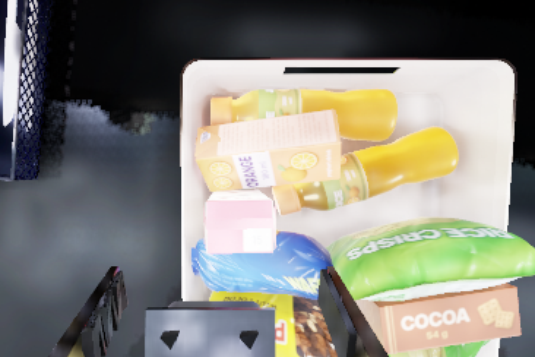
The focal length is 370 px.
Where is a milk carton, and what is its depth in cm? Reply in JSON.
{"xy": [250, 230], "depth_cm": 25.2}
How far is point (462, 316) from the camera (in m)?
0.26
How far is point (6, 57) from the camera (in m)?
0.36
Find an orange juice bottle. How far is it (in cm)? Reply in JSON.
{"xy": [377, 171], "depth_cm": 32.5}
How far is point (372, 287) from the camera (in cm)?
24.1
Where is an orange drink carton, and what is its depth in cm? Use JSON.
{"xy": [253, 158], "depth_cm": 30.4}
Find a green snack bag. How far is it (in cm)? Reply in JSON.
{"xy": [376, 268], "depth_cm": 24.7}
